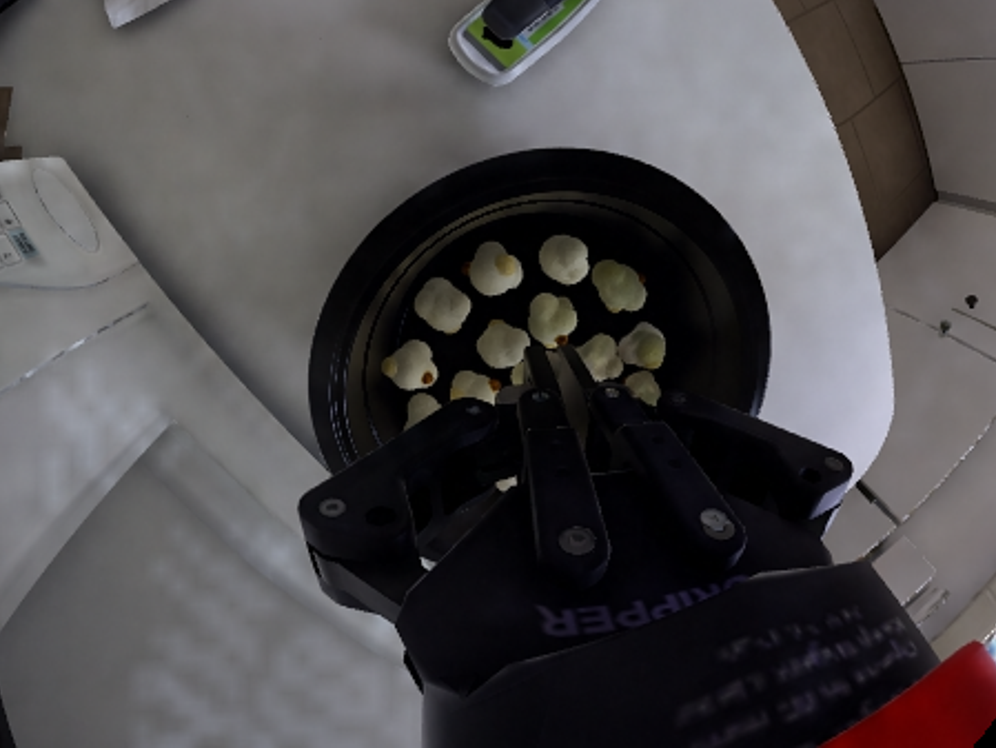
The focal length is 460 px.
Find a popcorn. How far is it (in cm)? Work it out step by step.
Pixel: (555, 316)
Edge pixels: (528, 320), (576, 320)
Size in pixels = 576 - 528 = 48 px
Real size ≈ 2.0 cm
Distance = focal length × real size / size in pixels = 460 × 2.0 / 48 = 19.2 cm
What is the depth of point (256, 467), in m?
0.213
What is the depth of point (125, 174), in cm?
21.5
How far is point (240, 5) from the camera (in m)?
0.188
